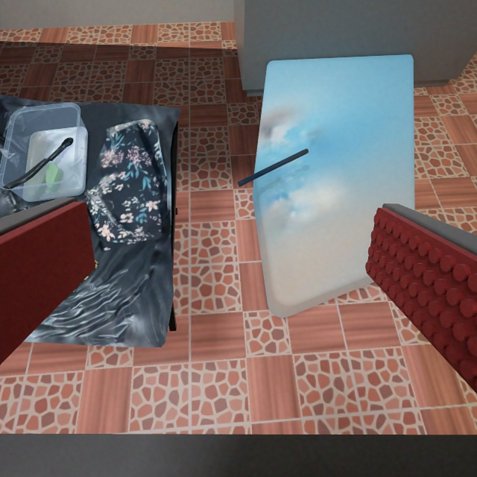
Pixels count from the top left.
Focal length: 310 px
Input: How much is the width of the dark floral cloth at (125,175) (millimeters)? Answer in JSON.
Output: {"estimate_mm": 154}
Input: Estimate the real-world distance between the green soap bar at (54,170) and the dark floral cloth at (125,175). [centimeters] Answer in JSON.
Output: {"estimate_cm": 12.8}
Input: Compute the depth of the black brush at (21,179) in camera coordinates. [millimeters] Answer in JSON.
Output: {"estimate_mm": 520}
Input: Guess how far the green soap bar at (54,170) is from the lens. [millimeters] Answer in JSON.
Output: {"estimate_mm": 573}
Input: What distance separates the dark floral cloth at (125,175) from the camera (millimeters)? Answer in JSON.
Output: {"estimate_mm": 593}
